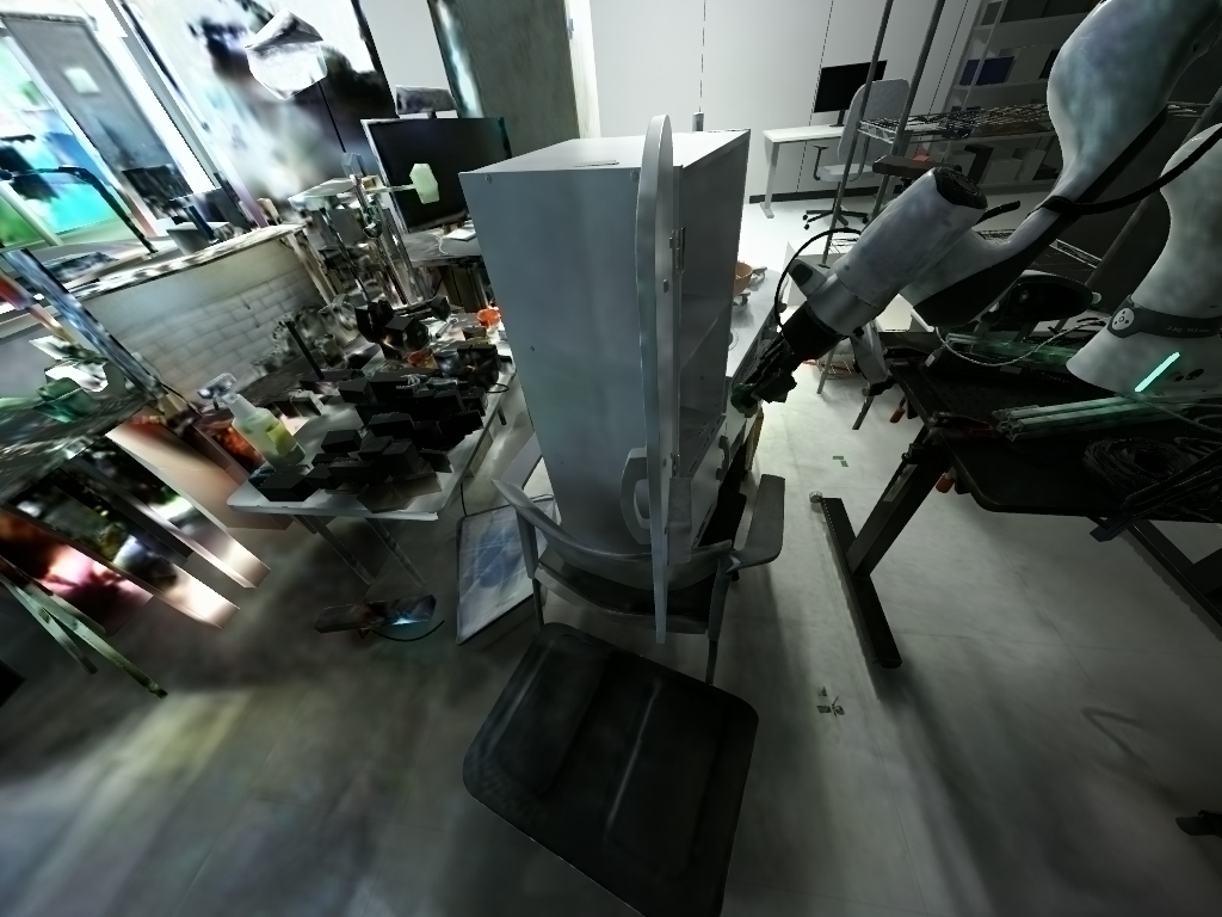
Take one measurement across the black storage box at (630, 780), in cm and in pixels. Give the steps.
Actual size ≈ 55.4 cm
Edge pixels: (484, 720), (738, 826)
Size in the image = sqrt((738 - 484)^2 + (826 - 720)^2) = 275 px
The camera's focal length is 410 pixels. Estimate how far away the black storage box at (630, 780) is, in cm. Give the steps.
Depth = focal length * actual size / size in the image = 410 * 55.4 / 275 = 82.6 cm
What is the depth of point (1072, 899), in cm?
84.4
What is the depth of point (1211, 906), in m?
0.821
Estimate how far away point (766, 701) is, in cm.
115.3
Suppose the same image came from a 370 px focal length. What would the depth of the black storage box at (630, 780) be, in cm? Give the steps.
Depth = focal length * actual size / size in the image = 370 * 55.4 / 275 = 74.5 cm
